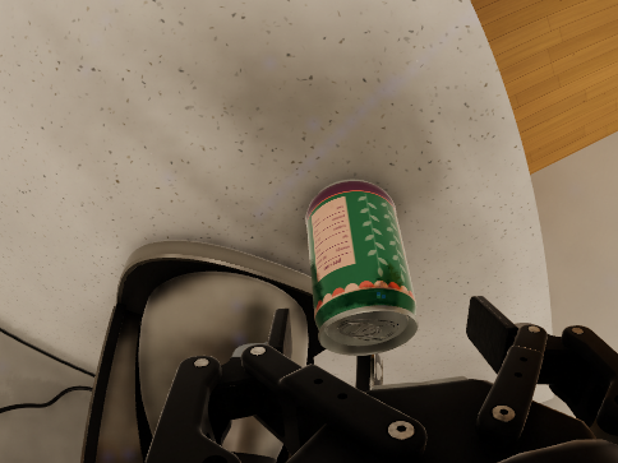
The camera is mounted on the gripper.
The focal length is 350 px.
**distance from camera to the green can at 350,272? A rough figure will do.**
Approx. 0.16 meters.

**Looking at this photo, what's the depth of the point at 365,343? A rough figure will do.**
Approx. 0.18 meters.

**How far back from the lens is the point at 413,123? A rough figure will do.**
Approx. 0.18 meters.

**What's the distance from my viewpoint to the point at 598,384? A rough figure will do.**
Approx. 0.08 meters.

